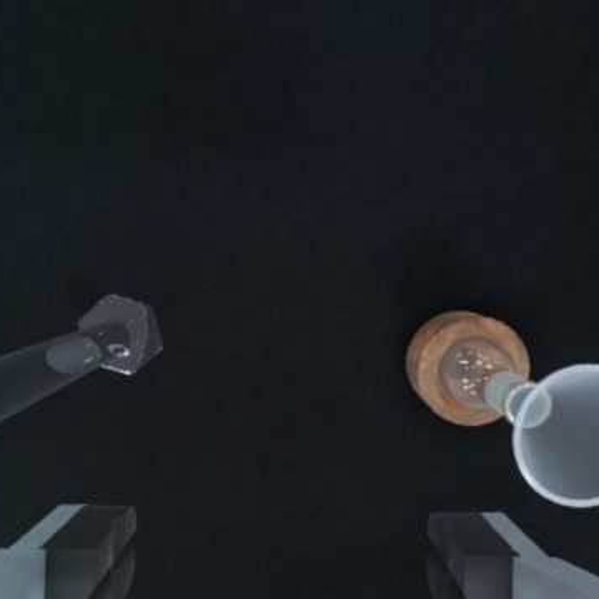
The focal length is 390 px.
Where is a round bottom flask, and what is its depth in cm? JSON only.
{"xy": [475, 375], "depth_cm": 24.7}
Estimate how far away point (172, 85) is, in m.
0.281
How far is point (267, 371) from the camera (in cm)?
30.3
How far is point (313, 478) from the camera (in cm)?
31.2
